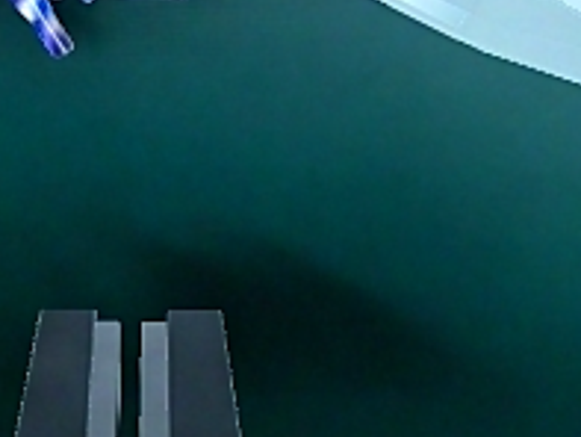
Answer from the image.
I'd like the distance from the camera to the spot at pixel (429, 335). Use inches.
9.3
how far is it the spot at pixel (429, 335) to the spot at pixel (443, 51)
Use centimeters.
4.4
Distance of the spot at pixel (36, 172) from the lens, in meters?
0.220
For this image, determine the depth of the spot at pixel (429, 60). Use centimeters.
21.8
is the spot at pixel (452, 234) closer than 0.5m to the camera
Yep.
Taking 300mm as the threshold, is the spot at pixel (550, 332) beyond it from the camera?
Nope.
